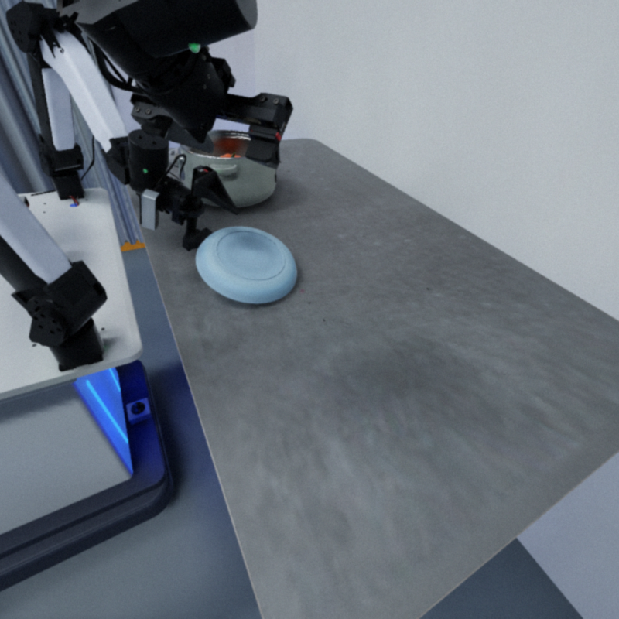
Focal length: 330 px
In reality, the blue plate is 19.0 cm wide.
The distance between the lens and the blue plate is 60.3 cm.
